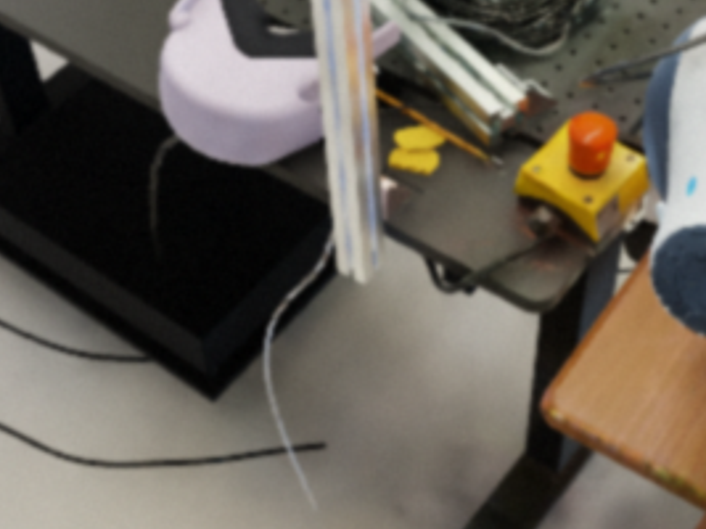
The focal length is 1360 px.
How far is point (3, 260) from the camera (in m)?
2.13
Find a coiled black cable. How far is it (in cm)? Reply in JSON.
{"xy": [546, 19], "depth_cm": 120.9}
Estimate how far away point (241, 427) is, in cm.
188.1
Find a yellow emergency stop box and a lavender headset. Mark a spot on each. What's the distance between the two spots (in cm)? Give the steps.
Yellow emergency stop box: pixel (569, 175), depth ≈ 106.9 cm
Lavender headset: pixel (241, 80), depth ≈ 116.0 cm
Gap across the image ≈ 26.8 cm
Depth gap = 116.0 − 106.9 = 9.1 cm
Total distance = √(gap across the image² + depth gap²) = √(26.8² + 9.1²) = 28.3 cm
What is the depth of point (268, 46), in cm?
119.4
